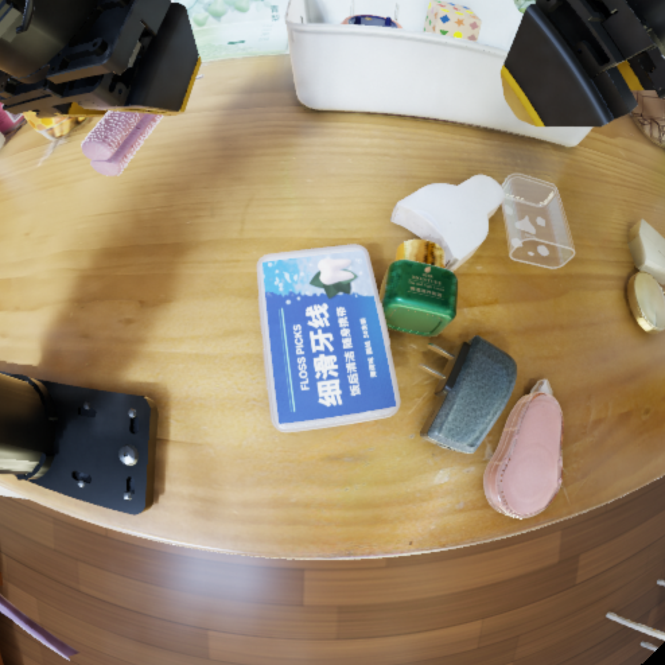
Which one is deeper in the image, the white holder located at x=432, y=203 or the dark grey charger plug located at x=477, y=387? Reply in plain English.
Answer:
The white holder, by depth.
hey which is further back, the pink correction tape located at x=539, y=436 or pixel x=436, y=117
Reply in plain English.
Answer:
Pixel x=436, y=117 is the more distant one.
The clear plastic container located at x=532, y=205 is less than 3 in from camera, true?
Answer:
no
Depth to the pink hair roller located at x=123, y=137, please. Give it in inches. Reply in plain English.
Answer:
Roughly 5 in from the viewpoint.
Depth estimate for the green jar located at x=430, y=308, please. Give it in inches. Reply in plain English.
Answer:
That's 6 in.
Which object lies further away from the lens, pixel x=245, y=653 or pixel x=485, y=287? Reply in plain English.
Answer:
Probably pixel x=245, y=653.
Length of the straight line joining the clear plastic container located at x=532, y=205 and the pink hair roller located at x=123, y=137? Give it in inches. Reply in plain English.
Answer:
It's about 10 in.
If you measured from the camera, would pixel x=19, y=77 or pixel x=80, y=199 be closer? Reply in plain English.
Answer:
Pixel x=19, y=77, it seems.
